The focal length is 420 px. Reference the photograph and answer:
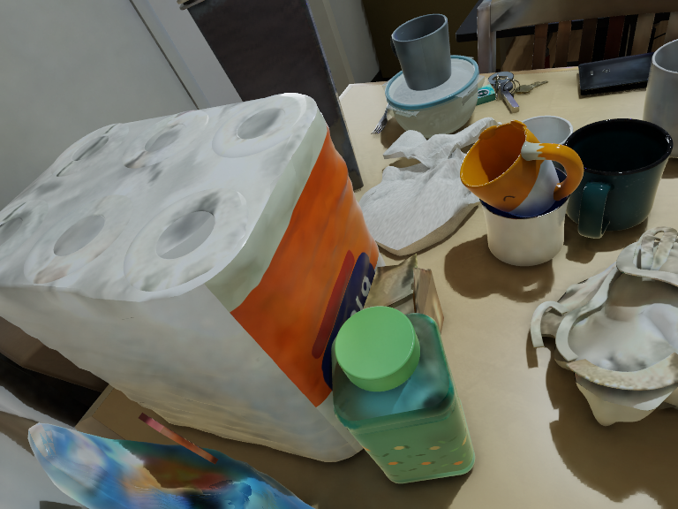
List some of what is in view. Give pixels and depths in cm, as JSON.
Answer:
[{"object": "green bottle", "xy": [425, 404], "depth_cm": 28.0}, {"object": "dark teal cup", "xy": [611, 192], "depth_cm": 46.5}, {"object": "orange cup", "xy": [518, 191], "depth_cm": 43.8}]

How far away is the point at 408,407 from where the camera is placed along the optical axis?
11.11 inches

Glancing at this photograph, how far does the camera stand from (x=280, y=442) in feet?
1.379

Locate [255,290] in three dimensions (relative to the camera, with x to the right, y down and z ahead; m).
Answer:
(-0.051, 0.022, 0.257)

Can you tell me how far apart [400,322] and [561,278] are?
0.965ft

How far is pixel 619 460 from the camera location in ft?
1.175

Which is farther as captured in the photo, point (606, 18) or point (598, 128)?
point (606, 18)

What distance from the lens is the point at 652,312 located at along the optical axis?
13.35 inches

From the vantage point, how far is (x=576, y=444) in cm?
37.6

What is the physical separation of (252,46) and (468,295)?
16.49 inches

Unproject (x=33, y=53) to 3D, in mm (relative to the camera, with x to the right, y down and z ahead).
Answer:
(-808, -532, 1107)

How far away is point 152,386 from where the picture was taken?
39.8cm

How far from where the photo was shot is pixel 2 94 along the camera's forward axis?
3.496 feet

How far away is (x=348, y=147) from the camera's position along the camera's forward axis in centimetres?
66.3

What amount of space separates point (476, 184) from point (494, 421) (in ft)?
0.854

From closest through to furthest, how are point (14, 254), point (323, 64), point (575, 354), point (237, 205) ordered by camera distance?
point (237, 205), point (14, 254), point (575, 354), point (323, 64)

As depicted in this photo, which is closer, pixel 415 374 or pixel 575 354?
pixel 415 374

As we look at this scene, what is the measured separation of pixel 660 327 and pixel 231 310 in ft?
1.079
